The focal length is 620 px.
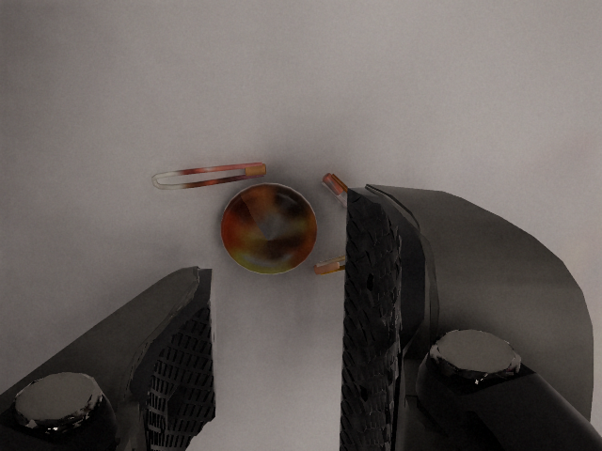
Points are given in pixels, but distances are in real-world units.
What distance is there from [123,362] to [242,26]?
6.5 centimetres

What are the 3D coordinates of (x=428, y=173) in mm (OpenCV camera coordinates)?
(26, -11, 125)

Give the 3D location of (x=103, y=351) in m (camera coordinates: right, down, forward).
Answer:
(-0.025, 0.016, 0.079)

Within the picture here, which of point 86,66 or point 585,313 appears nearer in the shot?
point 585,313

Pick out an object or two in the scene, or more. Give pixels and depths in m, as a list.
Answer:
- copper pin [334,180]: 0.123 m
- shiny round button [265,222]: 0.120 m

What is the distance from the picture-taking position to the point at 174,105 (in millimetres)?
119

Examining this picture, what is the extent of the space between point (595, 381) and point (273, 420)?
0.253 ft

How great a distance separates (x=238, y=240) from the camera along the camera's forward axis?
0.403ft

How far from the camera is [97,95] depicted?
0.118 metres

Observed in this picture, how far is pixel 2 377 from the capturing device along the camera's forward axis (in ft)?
0.474

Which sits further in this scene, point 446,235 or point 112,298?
point 112,298

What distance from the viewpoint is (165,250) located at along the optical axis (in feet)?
0.431

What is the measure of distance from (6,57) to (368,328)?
0.275ft

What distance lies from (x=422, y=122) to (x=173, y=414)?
0.071 m

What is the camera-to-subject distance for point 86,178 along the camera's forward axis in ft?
0.409

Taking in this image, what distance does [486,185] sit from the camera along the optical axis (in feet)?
0.414

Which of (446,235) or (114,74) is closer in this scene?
(446,235)

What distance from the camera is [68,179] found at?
0.409 ft
